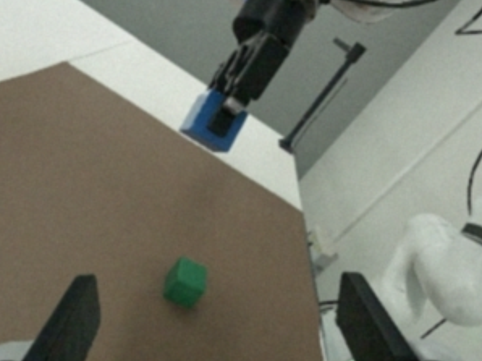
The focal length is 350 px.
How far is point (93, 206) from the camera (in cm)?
59.5
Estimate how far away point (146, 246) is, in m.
0.59
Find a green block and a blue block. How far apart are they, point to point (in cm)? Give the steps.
Green block: at (186, 285), depth ≈ 51.6 cm
Blue block: at (206, 99), depth ≈ 35.3 cm
Difference across the image ≈ 24.8 cm
Depth difference = 51.6 − 35.3 = 16.3 cm
Straight-line distance = √(difference across the image² + depth difference²) = √(24.8² + 16.3²) = 29.7 cm
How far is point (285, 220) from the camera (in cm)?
94.9
